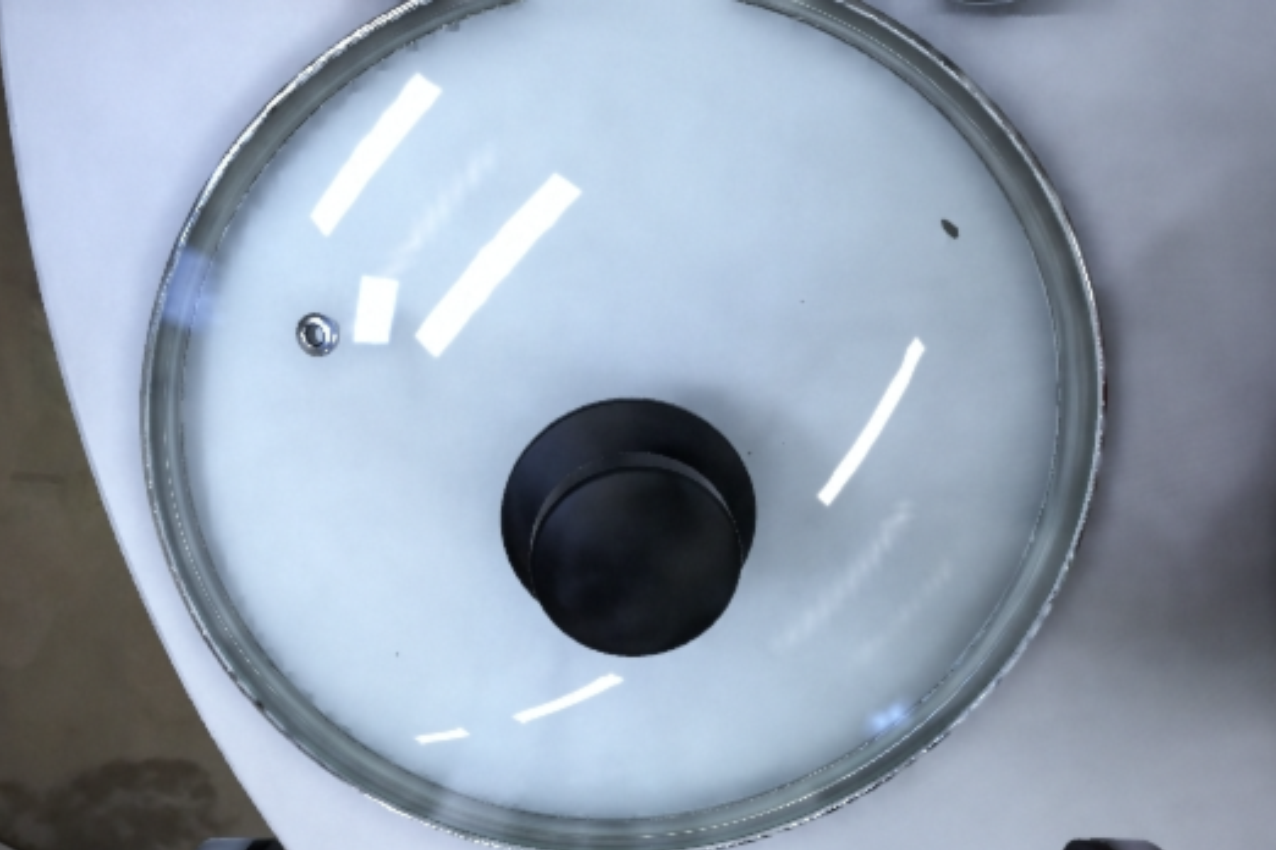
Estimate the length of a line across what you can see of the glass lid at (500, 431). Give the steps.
Physical span ≈ 24.4 cm
Opposite edges: (139, 431), (1104, 431)
Span in pixels = 1104 − 139 = 965 px
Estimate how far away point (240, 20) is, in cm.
17.8
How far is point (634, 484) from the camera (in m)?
0.154
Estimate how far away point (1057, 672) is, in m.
0.235
